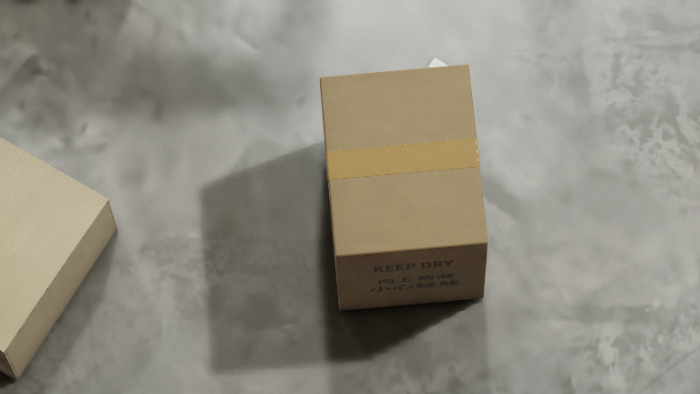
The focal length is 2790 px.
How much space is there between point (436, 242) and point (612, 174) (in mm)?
451

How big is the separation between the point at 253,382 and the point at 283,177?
35.4 cm

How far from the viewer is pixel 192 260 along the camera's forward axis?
4.544 metres

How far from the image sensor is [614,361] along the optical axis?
14.664ft

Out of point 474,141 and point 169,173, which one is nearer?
point 474,141

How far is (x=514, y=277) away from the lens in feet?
14.836

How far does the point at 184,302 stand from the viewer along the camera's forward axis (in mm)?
4519

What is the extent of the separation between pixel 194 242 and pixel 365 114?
408 mm

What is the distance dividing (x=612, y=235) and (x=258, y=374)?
24.41 inches

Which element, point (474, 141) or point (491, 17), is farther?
point (491, 17)

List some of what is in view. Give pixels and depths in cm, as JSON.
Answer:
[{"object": "carton", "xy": [419, 122], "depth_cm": 432.8}]

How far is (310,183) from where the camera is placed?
458.6 centimetres

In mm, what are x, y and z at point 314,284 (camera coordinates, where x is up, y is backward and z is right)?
(-141, -4526, -57)

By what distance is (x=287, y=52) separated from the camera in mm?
4667

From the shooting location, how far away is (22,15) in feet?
15.422

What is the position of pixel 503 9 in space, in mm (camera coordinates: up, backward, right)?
(315, -4686, 258)

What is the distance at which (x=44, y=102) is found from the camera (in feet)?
15.241
